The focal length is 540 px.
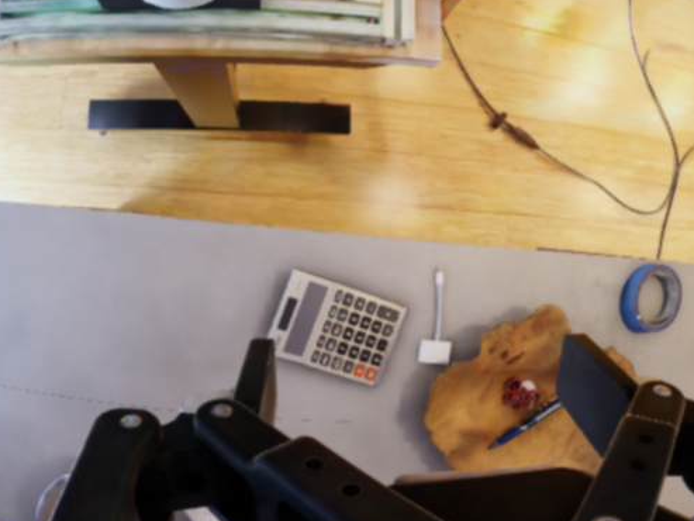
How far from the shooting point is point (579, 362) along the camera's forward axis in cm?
14.4

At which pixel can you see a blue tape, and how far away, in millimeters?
(659, 323), 678 millimeters

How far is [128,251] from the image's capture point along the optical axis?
575 millimetres

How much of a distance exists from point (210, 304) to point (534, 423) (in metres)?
0.42

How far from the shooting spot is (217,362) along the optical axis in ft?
1.97

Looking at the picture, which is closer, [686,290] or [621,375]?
[621,375]

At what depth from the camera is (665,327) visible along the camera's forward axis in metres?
0.67

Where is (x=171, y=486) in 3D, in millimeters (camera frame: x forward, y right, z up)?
(102, -36, -47)

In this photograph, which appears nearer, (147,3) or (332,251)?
(147,3)

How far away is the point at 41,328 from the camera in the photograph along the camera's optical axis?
564mm

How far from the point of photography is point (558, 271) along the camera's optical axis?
0.66 metres

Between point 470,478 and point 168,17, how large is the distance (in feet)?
1.78

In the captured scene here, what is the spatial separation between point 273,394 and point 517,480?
0.07m

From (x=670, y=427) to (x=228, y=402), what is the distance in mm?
90

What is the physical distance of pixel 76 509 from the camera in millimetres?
74

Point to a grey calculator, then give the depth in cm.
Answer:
[345, 335], 60.5 cm

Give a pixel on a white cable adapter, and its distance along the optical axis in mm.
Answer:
(435, 354), 634 mm

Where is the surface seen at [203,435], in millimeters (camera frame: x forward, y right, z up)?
(103, -28, -35)

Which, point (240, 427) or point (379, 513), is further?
point (240, 427)

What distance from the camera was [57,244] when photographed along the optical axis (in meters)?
0.56
